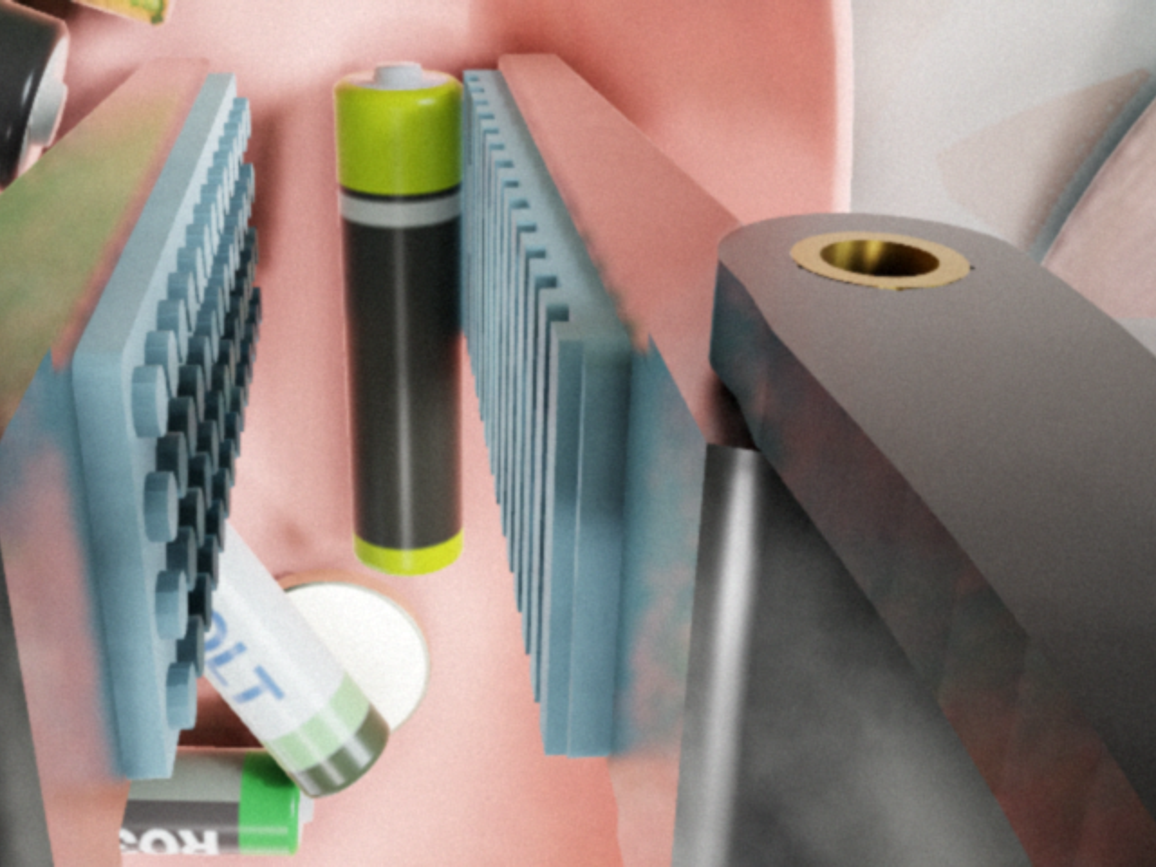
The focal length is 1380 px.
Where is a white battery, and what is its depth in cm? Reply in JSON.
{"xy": [282, 672], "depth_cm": 12.3}
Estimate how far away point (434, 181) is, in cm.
10.8
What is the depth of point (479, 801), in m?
0.140
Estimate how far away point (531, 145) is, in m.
0.088
